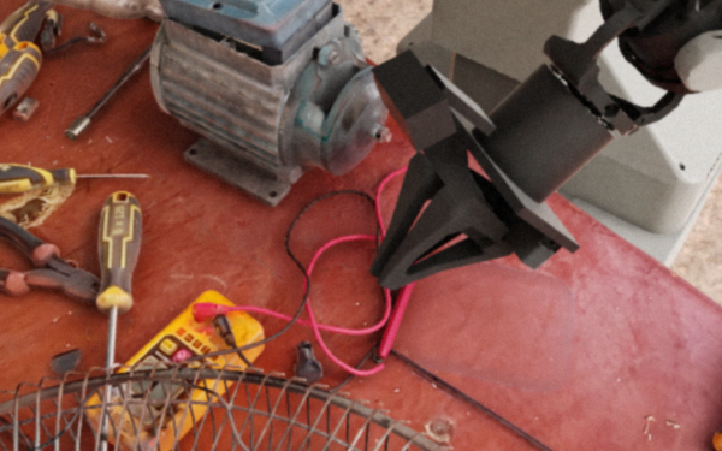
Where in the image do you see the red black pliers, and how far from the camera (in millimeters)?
(47,259), 561 millimeters

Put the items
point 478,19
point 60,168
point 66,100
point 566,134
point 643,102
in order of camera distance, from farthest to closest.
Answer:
point 643,102 > point 478,19 > point 66,100 > point 60,168 > point 566,134

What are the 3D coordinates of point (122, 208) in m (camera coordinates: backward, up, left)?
(-0.569, 0.011, 0.162)

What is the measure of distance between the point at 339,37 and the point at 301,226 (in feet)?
0.44

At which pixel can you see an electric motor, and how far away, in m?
[237, 92], 0.543 m

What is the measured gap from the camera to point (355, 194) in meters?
0.62

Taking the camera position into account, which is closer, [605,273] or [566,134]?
[566,134]

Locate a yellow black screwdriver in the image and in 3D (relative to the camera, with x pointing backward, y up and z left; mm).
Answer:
(111, 243), at (-548, -12, 163)

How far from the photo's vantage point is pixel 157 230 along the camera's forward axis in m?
0.59

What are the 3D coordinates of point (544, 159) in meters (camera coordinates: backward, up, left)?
(-0.443, 0.035, -0.096)

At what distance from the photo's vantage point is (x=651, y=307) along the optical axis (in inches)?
21.97

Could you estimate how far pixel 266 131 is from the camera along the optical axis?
0.55 metres

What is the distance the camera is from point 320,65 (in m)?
0.54

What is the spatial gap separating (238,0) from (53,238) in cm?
21.6

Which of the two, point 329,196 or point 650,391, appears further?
point 329,196

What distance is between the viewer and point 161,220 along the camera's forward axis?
598 millimetres

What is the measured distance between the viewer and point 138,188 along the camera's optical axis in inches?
24.30

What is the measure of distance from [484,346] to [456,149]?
14.2 centimetres

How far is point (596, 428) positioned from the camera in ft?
1.65

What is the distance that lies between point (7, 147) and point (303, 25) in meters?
0.27
